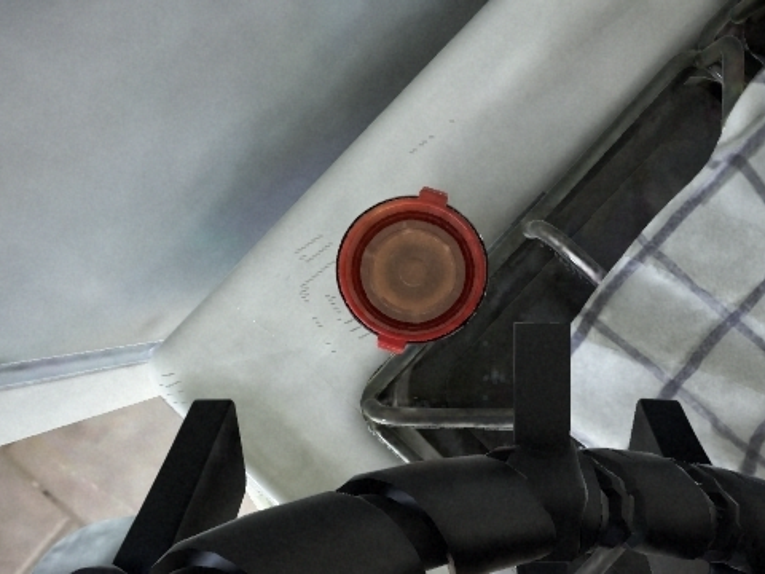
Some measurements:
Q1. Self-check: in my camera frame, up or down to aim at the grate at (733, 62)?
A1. up

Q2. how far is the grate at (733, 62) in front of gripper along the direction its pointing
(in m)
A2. around 0.163 meters

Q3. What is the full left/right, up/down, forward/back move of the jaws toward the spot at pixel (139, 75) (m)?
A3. left: 0.083 meters, up: 0.044 meters, forward: 0.091 meters

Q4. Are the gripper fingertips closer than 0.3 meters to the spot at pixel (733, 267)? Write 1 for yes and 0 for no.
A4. 1

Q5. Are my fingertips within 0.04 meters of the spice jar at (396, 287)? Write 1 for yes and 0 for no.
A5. 0

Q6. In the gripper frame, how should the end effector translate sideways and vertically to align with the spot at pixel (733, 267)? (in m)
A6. right: 0.109 meters, down: 0.030 meters

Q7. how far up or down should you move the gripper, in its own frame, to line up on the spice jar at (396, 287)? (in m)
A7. down: 0.010 meters

